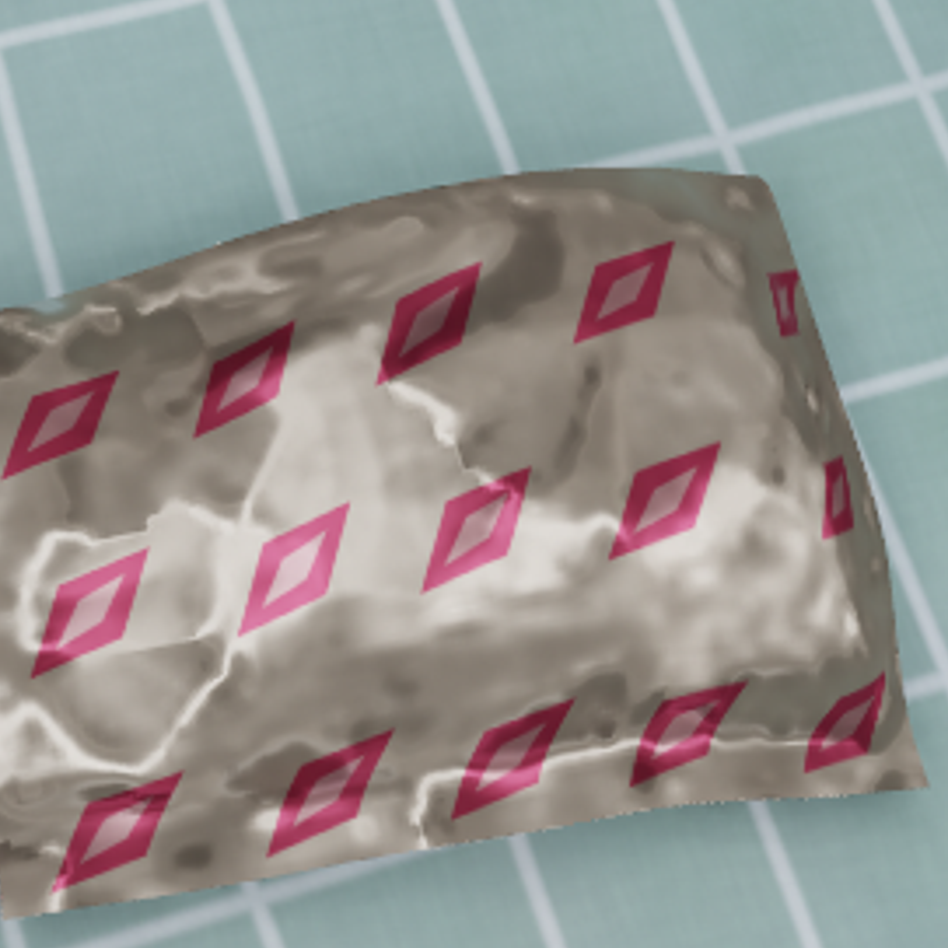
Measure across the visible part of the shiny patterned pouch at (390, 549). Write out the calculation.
True size ≈ 9.7 cm
Endpoints: (341, 206), (433, 846)
Apparent size = √((433 - 341)² + (846 - 206)²) = 647 px
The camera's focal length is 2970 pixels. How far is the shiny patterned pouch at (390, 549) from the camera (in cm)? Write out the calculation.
Distance from the camera = focal length · true size / apparent size = 2970 · 9.7 / 647 = 44.5 cm
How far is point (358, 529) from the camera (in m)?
0.429
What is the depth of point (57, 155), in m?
0.481
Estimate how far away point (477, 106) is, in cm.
49.5
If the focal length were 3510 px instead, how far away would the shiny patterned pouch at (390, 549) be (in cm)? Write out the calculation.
Distance from the camera = focal length · true size / apparent size = 3510 · 9.7 / 647 = 52.6 cm
